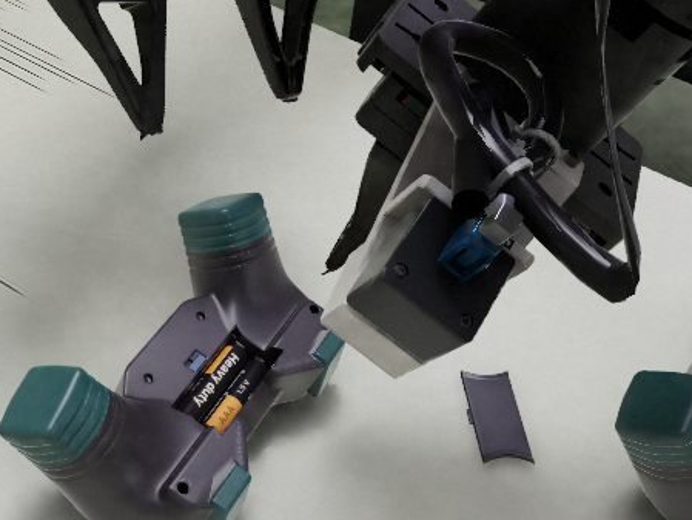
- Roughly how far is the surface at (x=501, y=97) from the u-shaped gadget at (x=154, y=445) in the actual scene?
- 7.1 inches
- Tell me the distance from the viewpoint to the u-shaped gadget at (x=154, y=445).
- 15.8 inches
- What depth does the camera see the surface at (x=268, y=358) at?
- 17.9 inches
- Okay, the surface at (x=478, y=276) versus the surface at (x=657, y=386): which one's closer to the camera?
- The surface at (x=478, y=276)
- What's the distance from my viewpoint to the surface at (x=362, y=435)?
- 18.4 inches
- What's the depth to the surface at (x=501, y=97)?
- 13.2 inches
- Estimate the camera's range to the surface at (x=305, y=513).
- 17.1 inches
